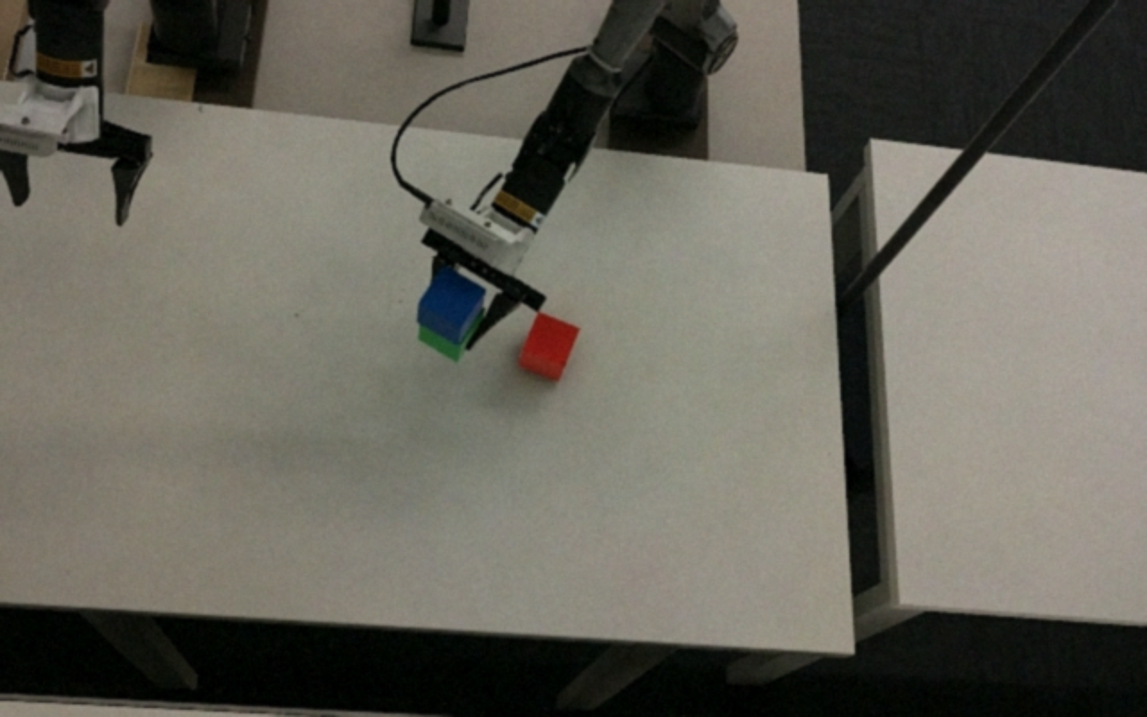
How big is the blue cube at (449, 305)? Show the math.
Real size ≈ 6.9 cm
Opposite edges: (433, 333), (466, 277)
Size in pixels = √((466 − 433)² + (333 − 277)²) = 65 px
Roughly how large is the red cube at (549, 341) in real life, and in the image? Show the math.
Real size ≈ 6.7 cm
Opposite edges: (537, 372), (559, 319)
Size in pixels = √((559 − 537)² + (372 − 319)²) = 57 px
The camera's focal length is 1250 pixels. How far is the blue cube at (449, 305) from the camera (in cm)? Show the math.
Distance from the camera = focal length × real size / size in pixels = 1250 × 6.9 / 65 = 132.7 cm
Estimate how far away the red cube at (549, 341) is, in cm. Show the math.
Distance from the camera = focal length × real size / size in pixels = 1250 × 6.7 / 57 = 146.9 cm
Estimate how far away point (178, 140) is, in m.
1.458
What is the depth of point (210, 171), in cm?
145.0
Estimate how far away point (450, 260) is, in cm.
132.0
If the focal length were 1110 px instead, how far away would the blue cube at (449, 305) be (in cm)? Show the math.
Distance from the camera = focal length × real size / size in pixels = 1110 × 6.9 / 65 = 117.8 cm
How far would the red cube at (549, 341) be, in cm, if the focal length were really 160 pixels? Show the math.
Distance from the camera = focal length × real size / size in pixels = 160 × 6.7 / 57 = 18.8 cm
